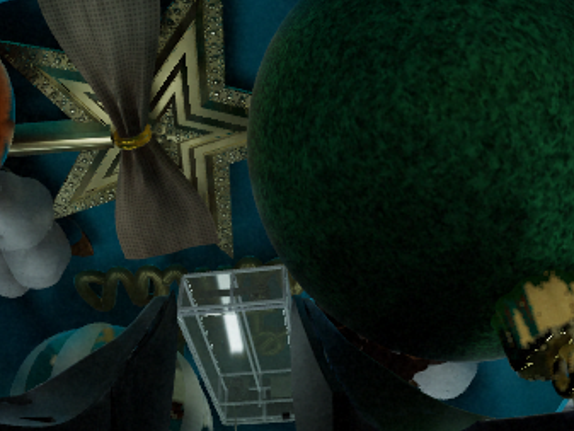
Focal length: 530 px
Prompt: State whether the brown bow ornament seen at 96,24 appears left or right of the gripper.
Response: left

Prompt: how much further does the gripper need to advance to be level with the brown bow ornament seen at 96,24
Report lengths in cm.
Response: 2.0

